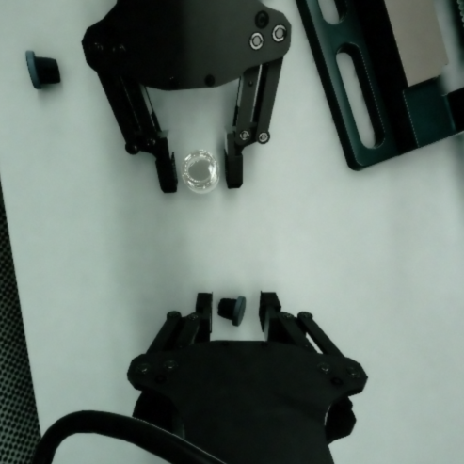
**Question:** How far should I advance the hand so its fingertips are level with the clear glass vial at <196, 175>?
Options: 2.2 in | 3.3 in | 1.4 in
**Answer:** 1.4 in

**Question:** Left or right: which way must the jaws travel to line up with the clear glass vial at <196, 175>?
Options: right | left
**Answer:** left

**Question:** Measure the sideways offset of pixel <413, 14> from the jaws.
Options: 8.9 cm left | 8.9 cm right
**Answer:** 8.9 cm right

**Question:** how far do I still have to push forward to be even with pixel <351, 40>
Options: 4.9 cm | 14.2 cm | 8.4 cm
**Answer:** 4.9 cm

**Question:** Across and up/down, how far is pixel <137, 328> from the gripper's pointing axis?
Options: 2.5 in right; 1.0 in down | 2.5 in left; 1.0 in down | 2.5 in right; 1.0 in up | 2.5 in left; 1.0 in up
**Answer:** 2.5 in left; 1.0 in down

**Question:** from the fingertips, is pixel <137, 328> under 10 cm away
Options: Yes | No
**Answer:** Yes

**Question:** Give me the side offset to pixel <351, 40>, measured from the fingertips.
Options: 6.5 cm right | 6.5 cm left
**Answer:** 6.5 cm right

